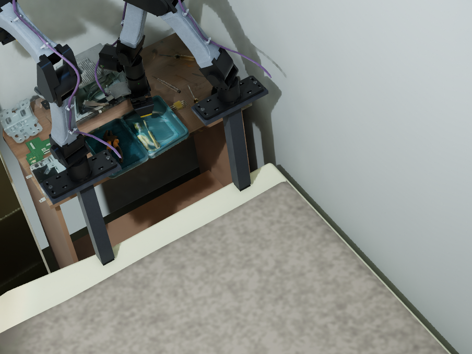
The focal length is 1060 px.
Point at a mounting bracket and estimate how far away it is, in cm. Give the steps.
Location: (14, 119)
Endpoints: (4, 130), (32, 115)
Size in the image = √((32 - 4)² + (130 - 115)²) = 32 px
Actual size ≈ 10.0 cm
Distance from the camera = focal length · actual size / size in the image = 1060 · 10.0 / 32 = 331.2 cm
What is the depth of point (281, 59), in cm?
298.8
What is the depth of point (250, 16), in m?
3.045
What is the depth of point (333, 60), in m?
2.693
